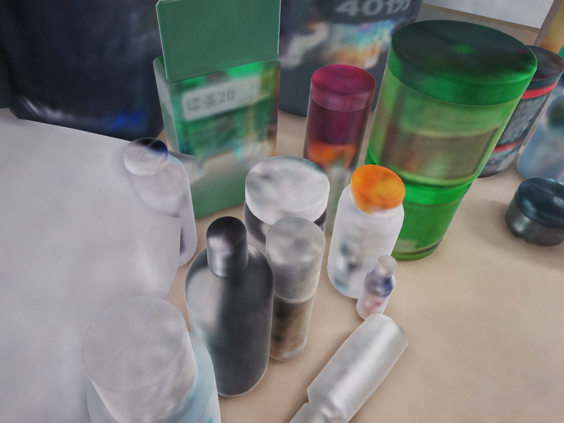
How distant is the point at (68, 193) from the green container at pixel (426, 152)? Measure in mm.
=> 239 mm
Let me check the distance from the silver container at pixel (359, 379) to the translucent bottle at pixel (147, 167). Measure in mm.
=> 199 mm
how about the translucent bottle at pixel (147, 167), is it farther than 500 mm from the camera
=> No
I want the depth gap: how far behind the point at (48, 408) is the silver container at pixel (359, 379)? Measure in mm.
=> 75 mm
How far back from the lens is the green container at pixel (426, 152)? Measure in mm.
=> 298 mm
Let me know the depth of the point at (248, 97). Measure in mm.
=> 339 mm
Estimate how far the point at (48, 408) lies from the point at (354, 356) in the physical scene. Measure in mm.
=> 180 mm
